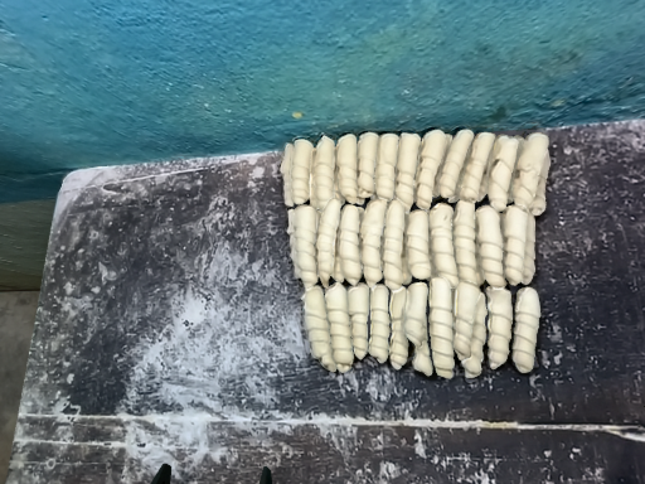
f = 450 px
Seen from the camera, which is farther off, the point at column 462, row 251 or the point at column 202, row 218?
The point at column 202, row 218
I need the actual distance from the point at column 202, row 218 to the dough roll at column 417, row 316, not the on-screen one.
Approx. 30.3 cm
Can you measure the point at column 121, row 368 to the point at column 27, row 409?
Approx. 13.0 cm
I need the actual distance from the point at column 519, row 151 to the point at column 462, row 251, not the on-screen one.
Approx. 14.4 cm
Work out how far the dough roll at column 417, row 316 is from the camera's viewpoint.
Approx. 47.1 cm
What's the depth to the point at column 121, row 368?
Approx. 54.8 cm
